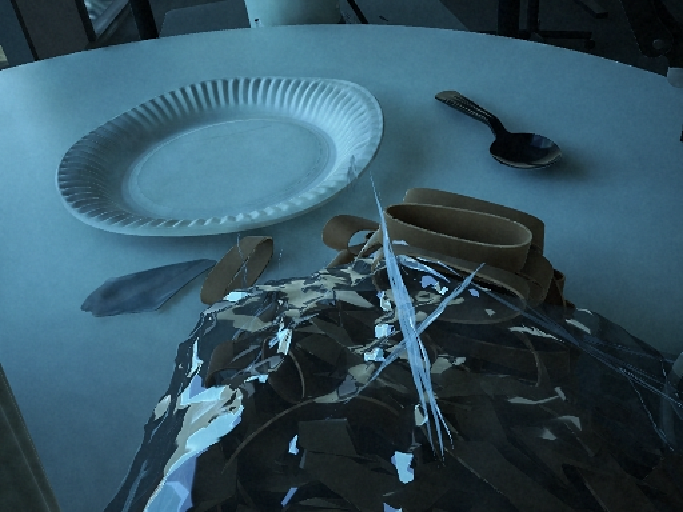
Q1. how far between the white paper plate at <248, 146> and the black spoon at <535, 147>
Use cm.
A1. about 20.0cm

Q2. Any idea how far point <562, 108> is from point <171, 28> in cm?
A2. about 122.0cm

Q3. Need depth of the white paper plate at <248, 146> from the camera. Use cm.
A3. about 46.0cm

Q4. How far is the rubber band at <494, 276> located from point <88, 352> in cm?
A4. about 20.5cm

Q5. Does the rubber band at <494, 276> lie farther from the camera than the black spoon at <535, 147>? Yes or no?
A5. no

